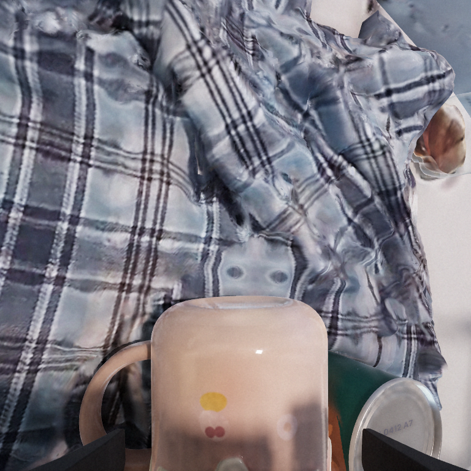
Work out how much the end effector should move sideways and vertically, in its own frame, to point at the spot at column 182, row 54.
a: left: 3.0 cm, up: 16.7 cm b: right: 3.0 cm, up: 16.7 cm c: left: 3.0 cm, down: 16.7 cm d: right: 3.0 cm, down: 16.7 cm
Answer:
a
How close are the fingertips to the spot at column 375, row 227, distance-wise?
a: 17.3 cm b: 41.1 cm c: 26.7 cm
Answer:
a
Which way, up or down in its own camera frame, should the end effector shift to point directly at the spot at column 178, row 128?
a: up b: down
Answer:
a
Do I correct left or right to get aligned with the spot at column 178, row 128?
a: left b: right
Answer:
a
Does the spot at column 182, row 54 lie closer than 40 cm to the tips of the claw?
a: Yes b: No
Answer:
a
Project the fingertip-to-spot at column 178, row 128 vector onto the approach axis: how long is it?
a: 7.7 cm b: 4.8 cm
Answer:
a
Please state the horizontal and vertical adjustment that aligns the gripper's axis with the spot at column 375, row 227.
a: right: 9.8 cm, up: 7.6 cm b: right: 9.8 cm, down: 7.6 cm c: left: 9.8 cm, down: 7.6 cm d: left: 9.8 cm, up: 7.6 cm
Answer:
a
